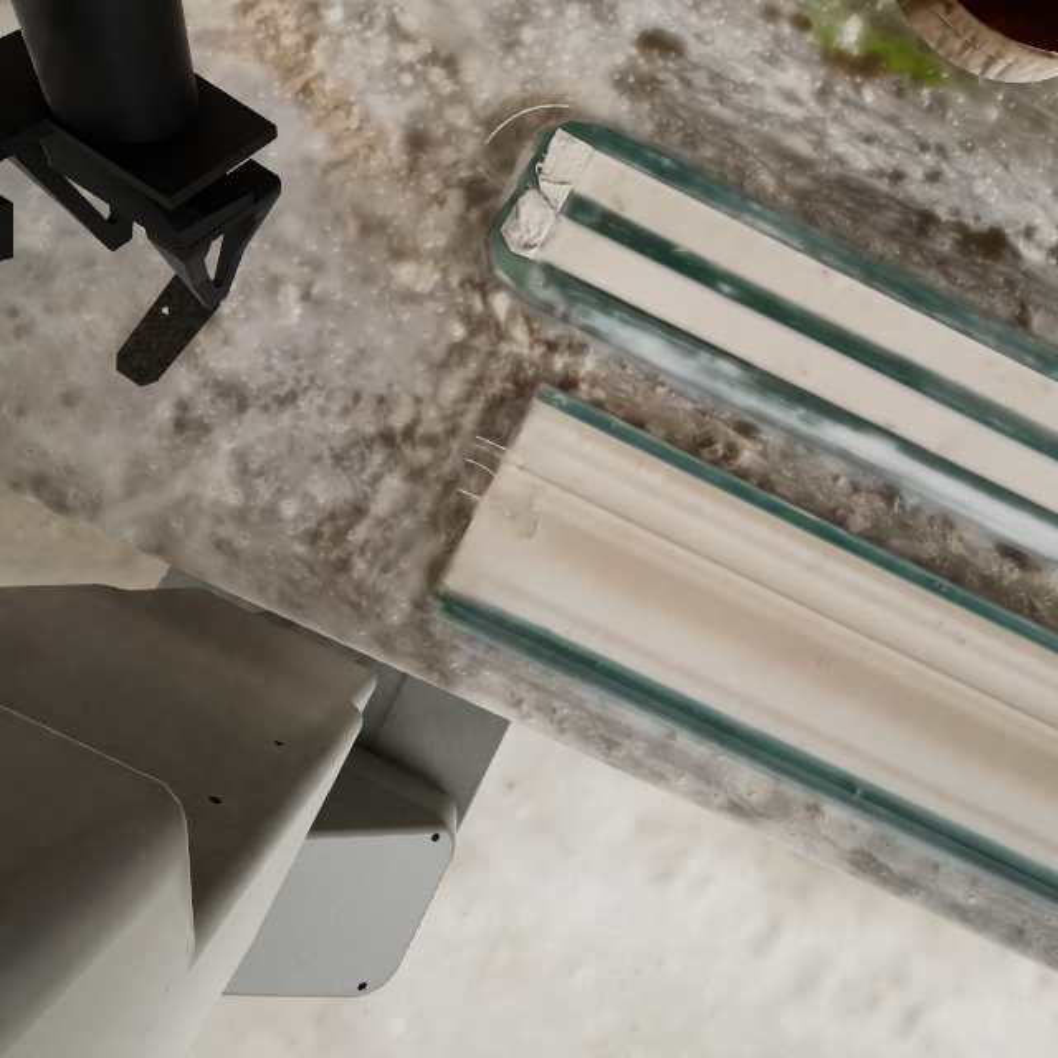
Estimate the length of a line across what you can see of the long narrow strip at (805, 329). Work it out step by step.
True size: about 12.3 cm
Edge pixels: (762, 418), (846, 249)
Size in the image = sqrt((846 - 762)^2 + (418 - 249)^2) = 189 px
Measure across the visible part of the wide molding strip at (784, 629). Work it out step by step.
True size: about 14.8 cm
Edge pixels: (730, 745), (834, 524)
Size in the image = sqrt((834 - 730)^2 + (745 - 524)^2) = 244 px
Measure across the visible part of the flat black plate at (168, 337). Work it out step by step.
True size: about 3.0 cm
Edge pixels: (142, 318), (183, 348)
Size in the image = sqrt((183 - 142)^2 + (348 - 318)^2) = 51 px
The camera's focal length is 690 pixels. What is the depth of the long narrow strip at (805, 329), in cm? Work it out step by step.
Distance from the camera = focal length * true size / size in the image = 690 * 12.3 / 189 = 44.9 cm
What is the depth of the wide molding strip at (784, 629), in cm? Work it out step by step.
Distance from the camera = focal length * true size / size in the image = 690 * 14.8 / 244 = 41.9 cm
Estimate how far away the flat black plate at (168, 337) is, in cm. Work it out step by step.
Distance from the camera = focal length * true size / size in the image = 690 * 3.0 / 51 = 40.6 cm
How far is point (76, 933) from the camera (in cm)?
6.7
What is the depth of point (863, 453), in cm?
43.2
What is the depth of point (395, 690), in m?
0.926
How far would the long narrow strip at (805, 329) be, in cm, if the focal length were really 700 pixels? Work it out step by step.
Distance from the camera = focal length * true size / size in the image = 700 * 12.3 / 189 = 45.6 cm
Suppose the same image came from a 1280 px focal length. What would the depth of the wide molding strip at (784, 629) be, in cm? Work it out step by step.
Distance from the camera = focal length * true size / size in the image = 1280 * 14.8 / 244 = 77.6 cm
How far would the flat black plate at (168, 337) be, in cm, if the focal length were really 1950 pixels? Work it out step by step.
Distance from the camera = focal length * true size / size in the image = 1950 * 3.0 / 51 = 114.7 cm
